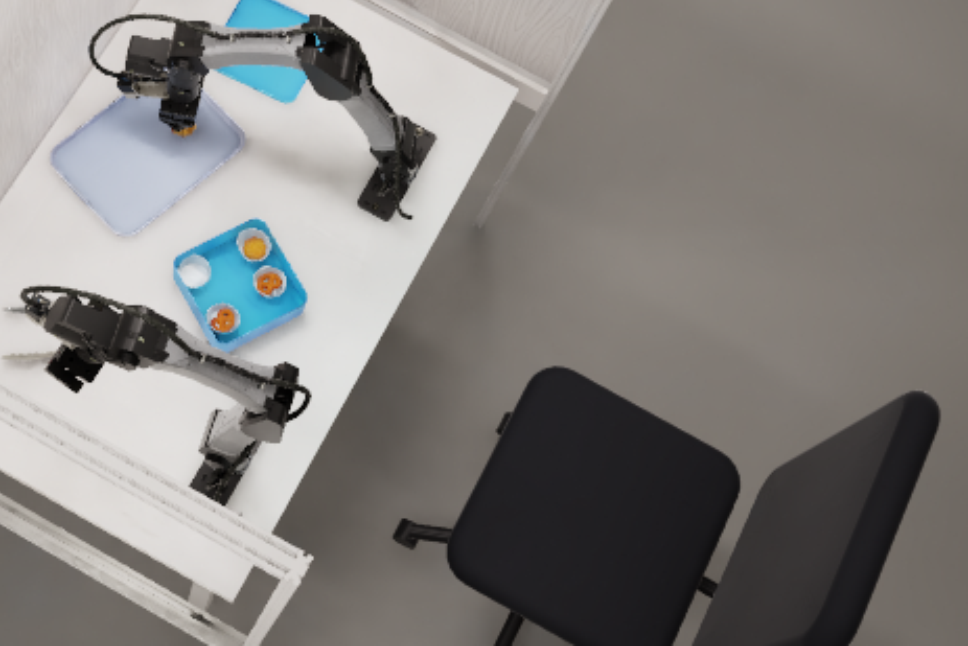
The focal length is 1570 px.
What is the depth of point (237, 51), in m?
2.539
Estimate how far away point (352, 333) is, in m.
2.784
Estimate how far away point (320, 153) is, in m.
2.896
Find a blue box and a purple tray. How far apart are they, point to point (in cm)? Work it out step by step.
Blue box: pixel (254, 323), depth ≈ 276.7 cm
Purple tray: pixel (139, 170), depth ≈ 284.1 cm
Difference across the image ≈ 34.5 cm
Depth difference = 284.1 − 276.7 = 7.4 cm
Distance = √(difference across the image² + depth difference²) = √(34.5² + 7.4²) = 35.3 cm
